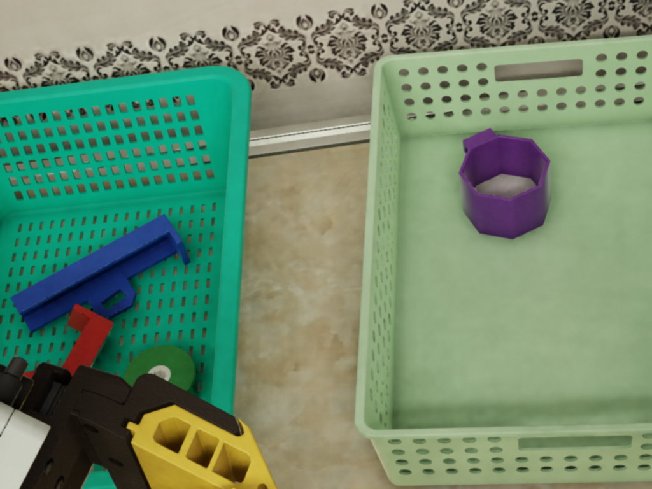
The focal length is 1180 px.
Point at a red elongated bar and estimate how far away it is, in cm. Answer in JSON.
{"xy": [88, 337], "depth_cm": 84.3}
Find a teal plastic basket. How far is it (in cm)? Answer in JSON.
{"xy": [219, 97], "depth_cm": 89.9}
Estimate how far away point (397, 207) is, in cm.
90.6
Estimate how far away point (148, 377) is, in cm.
40.7
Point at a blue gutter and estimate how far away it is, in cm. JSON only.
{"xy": [86, 276], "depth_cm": 87.9}
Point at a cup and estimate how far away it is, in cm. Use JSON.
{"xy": [488, 179], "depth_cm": 91.2}
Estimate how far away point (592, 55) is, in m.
0.886
